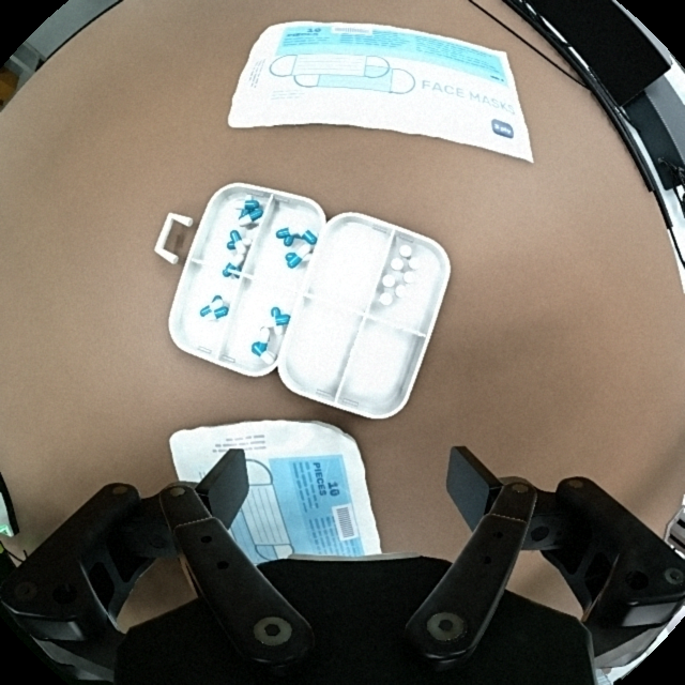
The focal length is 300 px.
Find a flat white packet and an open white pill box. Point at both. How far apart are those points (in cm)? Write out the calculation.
Flat white packet: at (363, 95), depth ≈ 17.2 cm
Open white pill box: at (276, 278), depth ≈ 17.5 cm
Offset in the image plane ≈ 15.5 cm
Depth offset = 17.5 − 17.2 = 0.3 cm
Distance = √(offset in the image plane² + depth offset²) = √(15.5² + 0.3²) = 15.5 cm
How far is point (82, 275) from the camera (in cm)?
19.1
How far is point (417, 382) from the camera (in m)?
0.193
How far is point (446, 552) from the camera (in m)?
0.201
